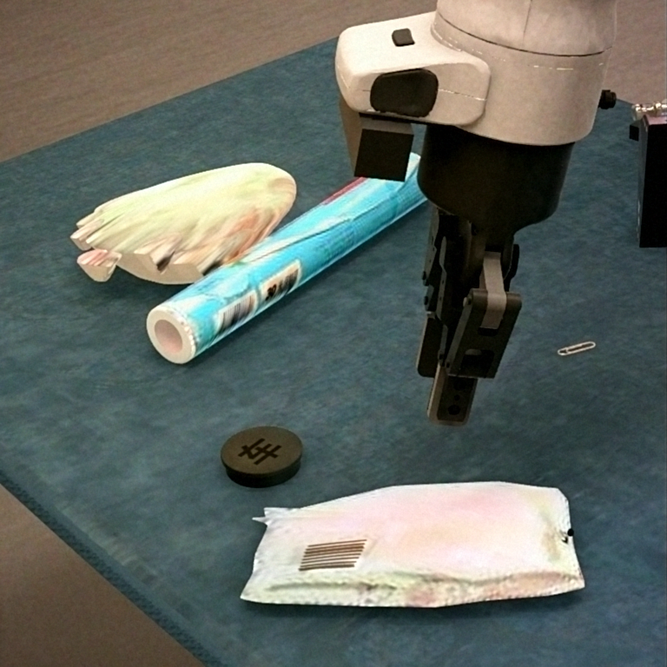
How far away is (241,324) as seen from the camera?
112.4 centimetres

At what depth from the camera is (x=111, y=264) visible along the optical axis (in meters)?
1.155

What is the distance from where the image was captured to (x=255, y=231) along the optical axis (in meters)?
1.166

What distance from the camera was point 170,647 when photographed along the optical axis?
1.937 m

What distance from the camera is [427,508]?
2.917ft

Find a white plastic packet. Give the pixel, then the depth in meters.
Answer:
(511, 550), 0.853 meters

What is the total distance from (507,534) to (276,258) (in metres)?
0.356

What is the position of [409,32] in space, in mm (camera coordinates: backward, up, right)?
(-747, 147, 37)

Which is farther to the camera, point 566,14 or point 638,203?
point 638,203

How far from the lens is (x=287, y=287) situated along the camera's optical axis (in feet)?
3.779

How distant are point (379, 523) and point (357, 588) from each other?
48 mm

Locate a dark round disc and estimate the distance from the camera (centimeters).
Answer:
(261, 450), 97.6 centimeters

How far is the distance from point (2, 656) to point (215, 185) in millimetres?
997

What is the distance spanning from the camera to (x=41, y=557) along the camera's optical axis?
2113 mm

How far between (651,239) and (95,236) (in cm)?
43.1

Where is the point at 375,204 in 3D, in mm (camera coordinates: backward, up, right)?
(-1221, 103, 34)

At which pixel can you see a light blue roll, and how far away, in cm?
[326, 237], 117.9 cm

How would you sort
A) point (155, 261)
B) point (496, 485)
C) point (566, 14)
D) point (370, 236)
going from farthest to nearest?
point (370, 236), point (155, 261), point (496, 485), point (566, 14)

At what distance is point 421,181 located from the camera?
0.777 m

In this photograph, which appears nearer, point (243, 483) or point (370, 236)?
point (243, 483)
